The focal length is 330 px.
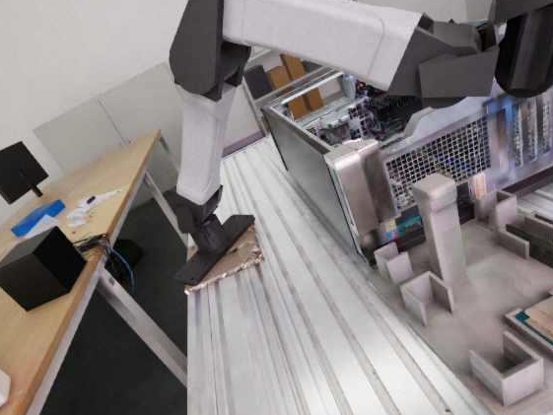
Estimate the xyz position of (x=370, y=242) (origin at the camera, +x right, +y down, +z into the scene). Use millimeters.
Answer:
(129, 49, 477)

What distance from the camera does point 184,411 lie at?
132.9 cm

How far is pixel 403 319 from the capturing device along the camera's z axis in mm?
390

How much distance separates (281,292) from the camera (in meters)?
0.502

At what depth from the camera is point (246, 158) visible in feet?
3.622

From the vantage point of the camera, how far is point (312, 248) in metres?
0.562

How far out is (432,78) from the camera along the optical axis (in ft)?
0.975

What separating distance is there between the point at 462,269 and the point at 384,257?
8.5 cm

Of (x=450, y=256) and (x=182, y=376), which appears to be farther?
(x=182, y=376)

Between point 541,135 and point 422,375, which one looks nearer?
point 422,375

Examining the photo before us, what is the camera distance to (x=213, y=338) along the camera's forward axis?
471 millimetres

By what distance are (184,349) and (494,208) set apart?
158.5 centimetres

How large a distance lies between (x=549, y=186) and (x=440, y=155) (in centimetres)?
15.3

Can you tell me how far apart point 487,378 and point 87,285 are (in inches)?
39.89

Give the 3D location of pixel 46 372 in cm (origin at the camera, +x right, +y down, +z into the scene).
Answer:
(-52.7, 37.7, 70.3)

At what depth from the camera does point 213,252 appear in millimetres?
617

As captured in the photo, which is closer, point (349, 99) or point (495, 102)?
point (495, 102)
